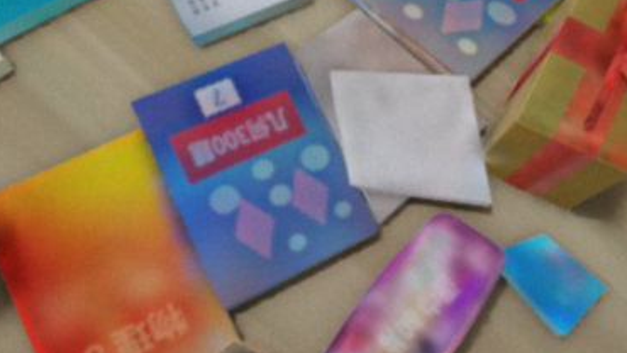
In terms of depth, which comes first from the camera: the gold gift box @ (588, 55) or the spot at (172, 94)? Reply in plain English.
The gold gift box @ (588, 55) and the spot at (172, 94) differ in depth, and the closer of them is the gold gift box @ (588, 55).

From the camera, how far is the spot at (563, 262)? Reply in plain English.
Relative to the camera, the spot at (563, 262) sits at a depth of 20.5 inches.

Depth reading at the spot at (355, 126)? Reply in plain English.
Measured from the camera, the spot at (355, 126) is 21.8 inches away.

